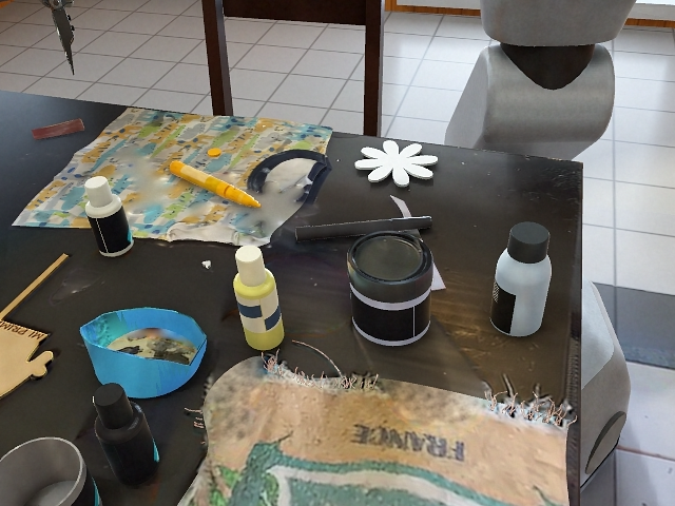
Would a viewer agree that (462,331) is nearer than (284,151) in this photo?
Yes

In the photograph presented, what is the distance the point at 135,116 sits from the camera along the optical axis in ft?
3.076

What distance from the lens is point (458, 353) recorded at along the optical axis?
58.9cm

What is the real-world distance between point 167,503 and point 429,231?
377 mm

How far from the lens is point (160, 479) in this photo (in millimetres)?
506

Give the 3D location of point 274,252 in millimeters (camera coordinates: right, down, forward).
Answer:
(-64, -1, 704)

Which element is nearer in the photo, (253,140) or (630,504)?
(253,140)

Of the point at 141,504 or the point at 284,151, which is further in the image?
the point at 284,151

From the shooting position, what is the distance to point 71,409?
558 mm

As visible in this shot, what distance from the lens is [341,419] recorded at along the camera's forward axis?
0.538 m

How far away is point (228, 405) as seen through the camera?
1.814 feet

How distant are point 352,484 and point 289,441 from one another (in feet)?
0.201

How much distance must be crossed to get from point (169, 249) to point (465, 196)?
329 mm

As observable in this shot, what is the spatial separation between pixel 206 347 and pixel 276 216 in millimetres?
193

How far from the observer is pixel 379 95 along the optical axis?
1314 mm

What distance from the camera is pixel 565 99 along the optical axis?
2.967 ft

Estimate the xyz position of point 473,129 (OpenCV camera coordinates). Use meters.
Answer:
(0.204, -0.187, 1.034)
